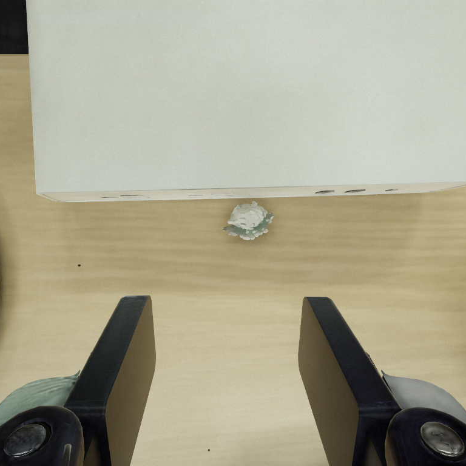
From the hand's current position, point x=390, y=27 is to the right.
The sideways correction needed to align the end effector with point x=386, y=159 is six centimetres right.
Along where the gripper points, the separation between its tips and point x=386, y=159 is five centimetres.
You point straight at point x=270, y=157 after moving two centimetres right and four centimetres up.
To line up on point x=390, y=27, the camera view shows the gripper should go up.
